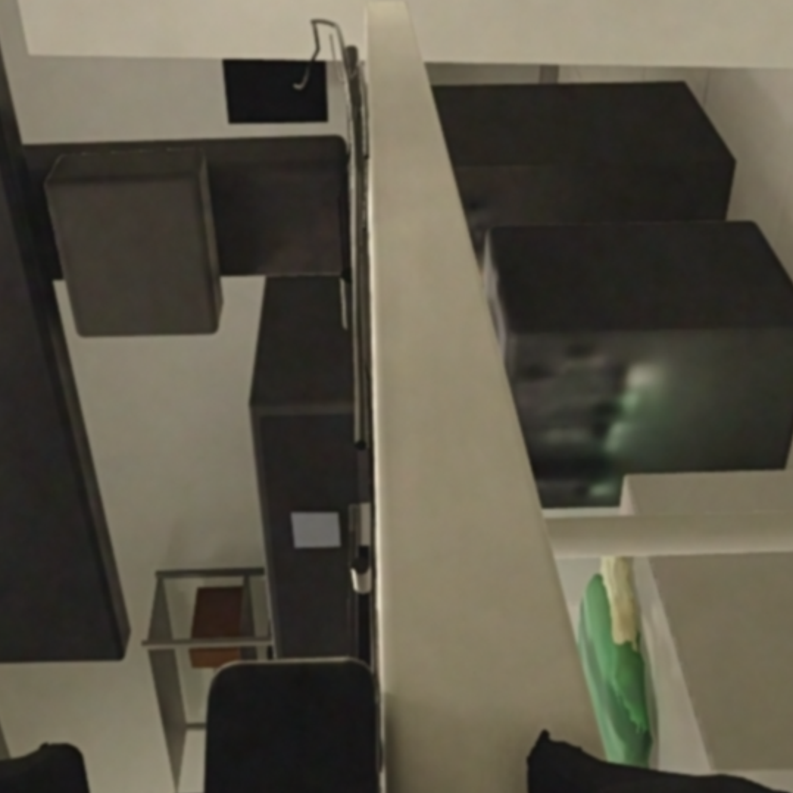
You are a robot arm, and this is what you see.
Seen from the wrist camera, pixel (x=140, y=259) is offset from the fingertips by 11.3 centimetres left.
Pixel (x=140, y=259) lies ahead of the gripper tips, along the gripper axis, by 40.2 centimetres.
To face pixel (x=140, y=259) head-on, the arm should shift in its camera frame up.
